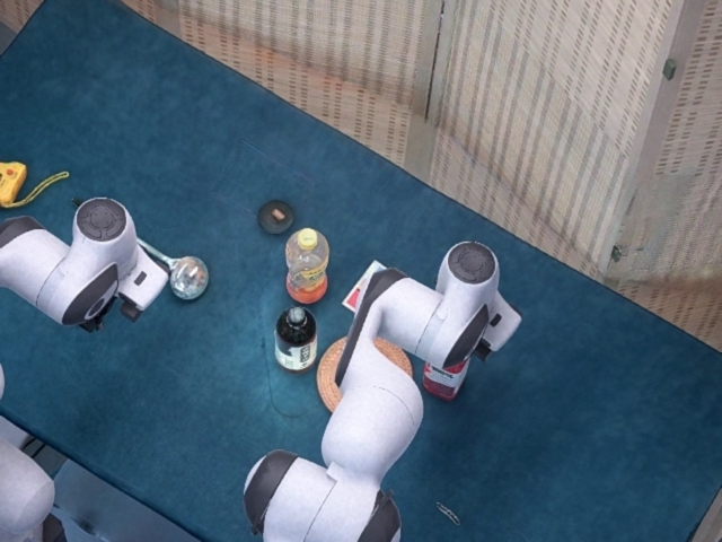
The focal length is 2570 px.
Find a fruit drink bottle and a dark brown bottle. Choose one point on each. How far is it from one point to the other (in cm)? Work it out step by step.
Fruit drink bottle: pixel (300, 273), depth ≈ 406.8 cm
Dark brown bottle: pixel (295, 341), depth ≈ 401.6 cm
Difference in the image plane ≈ 10.6 cm
Depth difference = 406.8 − 401.6 = 5.2 cm
Straight-line distance = √(difference in the image plane² + depth difference²) = √(10.6² + 5.2²) = 11.8 cm
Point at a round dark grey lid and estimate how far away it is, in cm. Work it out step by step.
Location: (280, 219)
Edges: (257, 217), (294, 217)
Size in the image = 294 − 257 = 37 px
Real size ≈ 6.1 cm
Distance from the camera = focal length × real size ÷ size in the image = 2570 × 6.1 ÷ 37 = 423.7 cm
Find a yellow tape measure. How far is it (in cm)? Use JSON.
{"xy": [9, 184], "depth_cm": 422.0}
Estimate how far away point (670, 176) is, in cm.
392.3
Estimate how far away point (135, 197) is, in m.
4.257
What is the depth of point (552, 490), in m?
4.099
